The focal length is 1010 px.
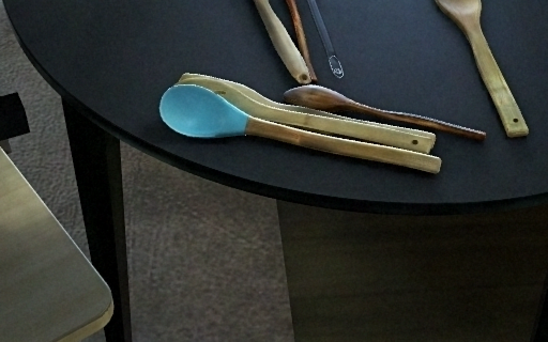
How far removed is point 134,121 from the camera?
1.12 meters

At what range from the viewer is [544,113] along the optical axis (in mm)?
1140

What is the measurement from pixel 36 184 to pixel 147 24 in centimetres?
92.6

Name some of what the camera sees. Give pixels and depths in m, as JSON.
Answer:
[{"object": "wooden utensil", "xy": [488, 70], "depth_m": 1.177}, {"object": "blue-headed spoon", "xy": [176, 103], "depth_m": 1.092}, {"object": "brown spoon", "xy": [337, 103], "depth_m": 1.125}]

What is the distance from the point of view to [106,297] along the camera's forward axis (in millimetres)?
982

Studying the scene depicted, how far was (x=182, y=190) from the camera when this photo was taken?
2075 millimetres

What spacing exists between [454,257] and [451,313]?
13.7 centimetres

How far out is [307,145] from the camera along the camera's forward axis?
108.6cm

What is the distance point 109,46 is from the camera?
1.21 metres

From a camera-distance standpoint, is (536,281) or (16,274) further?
(536,281)

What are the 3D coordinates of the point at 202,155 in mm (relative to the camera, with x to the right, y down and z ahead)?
(-77, -17, 1088)

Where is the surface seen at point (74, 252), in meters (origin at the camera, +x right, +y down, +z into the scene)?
(-0.202, 0.083, 1.021)

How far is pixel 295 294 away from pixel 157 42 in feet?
2.63

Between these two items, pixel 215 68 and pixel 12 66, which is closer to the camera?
pixel 215 68

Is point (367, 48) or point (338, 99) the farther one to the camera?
point (367, 48)

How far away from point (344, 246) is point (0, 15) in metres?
1.08

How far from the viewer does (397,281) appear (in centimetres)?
192.1

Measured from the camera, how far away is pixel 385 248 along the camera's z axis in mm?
1978
